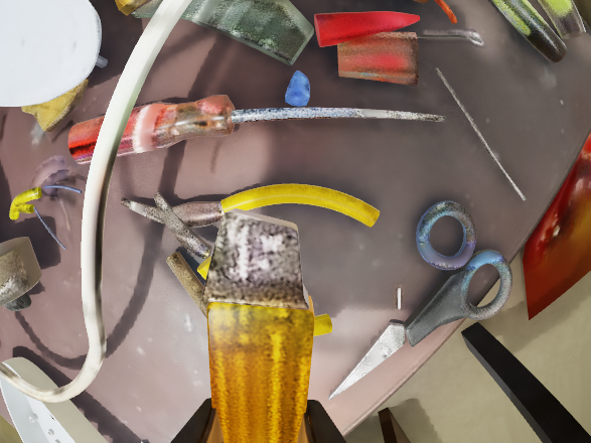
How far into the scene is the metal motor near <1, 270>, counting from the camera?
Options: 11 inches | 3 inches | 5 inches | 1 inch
5 inches
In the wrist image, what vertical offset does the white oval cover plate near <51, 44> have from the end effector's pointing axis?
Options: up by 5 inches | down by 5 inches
up by 5 inches
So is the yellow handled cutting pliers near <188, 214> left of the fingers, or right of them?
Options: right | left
left
